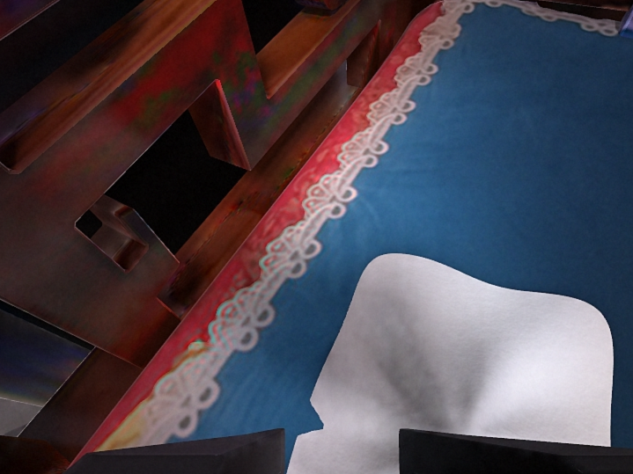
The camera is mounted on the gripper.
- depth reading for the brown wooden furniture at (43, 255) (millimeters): 136
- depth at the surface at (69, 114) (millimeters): 130
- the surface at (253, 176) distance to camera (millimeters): 323
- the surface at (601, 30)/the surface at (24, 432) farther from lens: surface at (601, 30)
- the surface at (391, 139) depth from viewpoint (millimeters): 283
